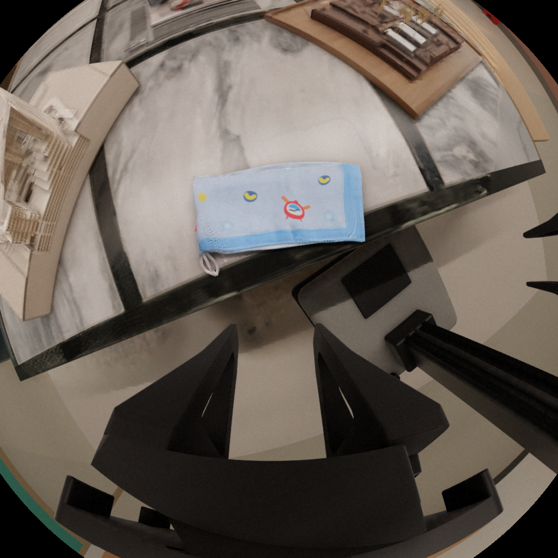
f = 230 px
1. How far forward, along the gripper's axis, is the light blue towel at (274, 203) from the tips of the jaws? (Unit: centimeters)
25.5 centimeters or so.
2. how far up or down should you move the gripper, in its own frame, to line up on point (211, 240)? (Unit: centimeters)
The up/down offset of point (211, 240) from the tool axis, in gripper coordinates, is 3.2 centimeters down.
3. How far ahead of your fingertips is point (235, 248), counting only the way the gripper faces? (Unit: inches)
Point (235, 248) is 8.8 inches ahead.
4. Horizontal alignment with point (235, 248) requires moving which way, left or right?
left
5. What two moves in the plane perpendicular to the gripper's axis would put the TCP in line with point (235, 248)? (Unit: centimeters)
The gripper should go 5.7 centimeters to the left and 4.5 centimeters down.
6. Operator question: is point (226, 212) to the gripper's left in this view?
yep
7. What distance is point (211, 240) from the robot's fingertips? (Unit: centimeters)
Around 24.6 centimeters, I'd say.
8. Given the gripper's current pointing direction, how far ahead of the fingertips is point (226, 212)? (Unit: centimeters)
Approx. 24.7 centimeters.
